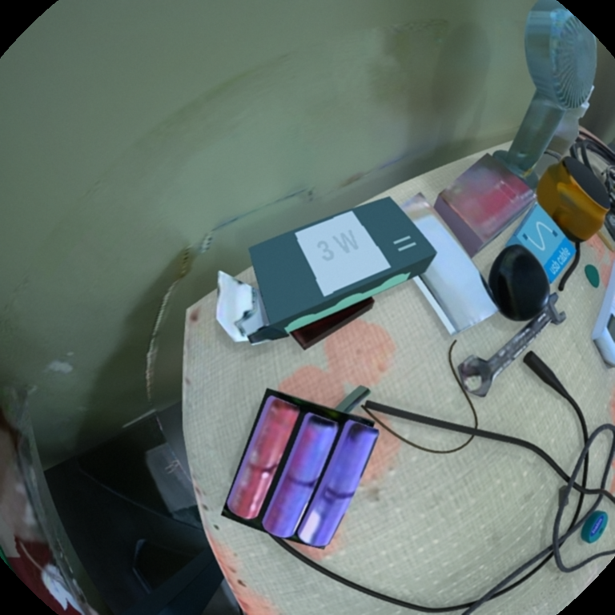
- How far apart are the dark green box located at (312, 280) and the dark brown block located at (339, 317) in real space, point to point, in inches? Reply in plain English.
- It's about 1.3 inches.
- Of the pale green mini fan located at (520, 162) and pixel (266, 455), which has the smaller depth? Reply in plain English.
- Looks like pixel (266, 455).
- From the camera, how far is the battery pack located at (270, 492), in inches? Reply in plain English.
- The battery pack located at (270, 492) sits about 4.5 inches away.
- what is distance between the battery pack located at (270, 492) and pixel (259, 340)
[inches] Reply in plain English.
- 3.3 inches
- What distance separates pixel (584, 212) from the camera, in inches? Reply in plain English.
- About 5.7 inches from the camera.
- Work out how far pixel (366, 305) is from the pale green mini fan located at (520, 162). [inches] Reply in plain English.
- That's roughly 9.0 inches.
